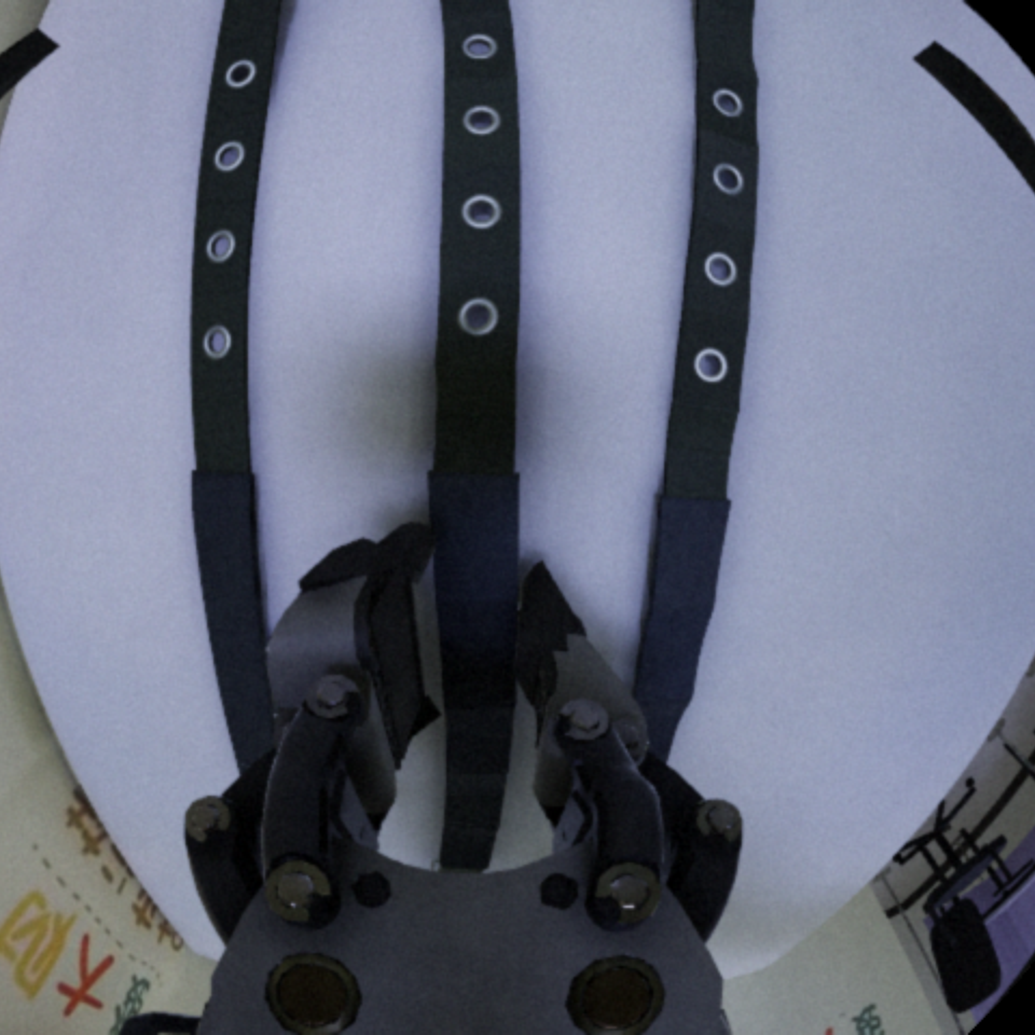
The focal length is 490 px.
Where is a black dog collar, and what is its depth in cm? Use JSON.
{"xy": [468, 270], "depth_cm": 10.5}
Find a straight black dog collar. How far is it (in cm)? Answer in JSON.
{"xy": [236, 113], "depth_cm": 9.4}
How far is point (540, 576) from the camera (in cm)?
12.2
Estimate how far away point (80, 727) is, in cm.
17.7
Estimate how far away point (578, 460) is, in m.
0.132
